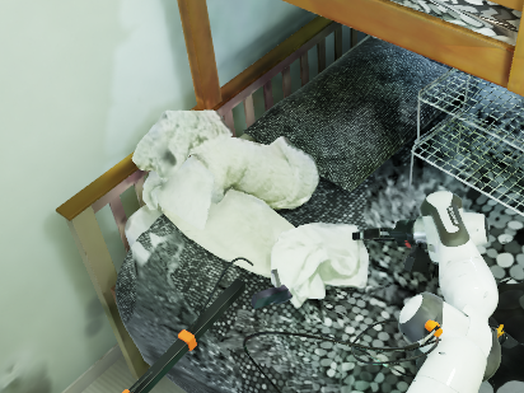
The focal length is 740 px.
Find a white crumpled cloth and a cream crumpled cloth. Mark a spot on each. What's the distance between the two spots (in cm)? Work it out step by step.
White crumpled cloth: at (295, 249), depth ≈ 199.9 cm
Cream crumpled cloth: at (196, 201), depth ≈ 218.7 cm
Difference in the image plane ≈ 32.4 cm
Depth difference = 218.7 - 199.9 = 18.8 cm
Distance = sqrt(difference in the image plane^2 + depth difference^2) = sqrt(32.4^2 + 18.8^2) = 37.5 cm
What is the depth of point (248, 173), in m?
2.18
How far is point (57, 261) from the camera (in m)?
2.37
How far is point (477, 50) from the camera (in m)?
1.54
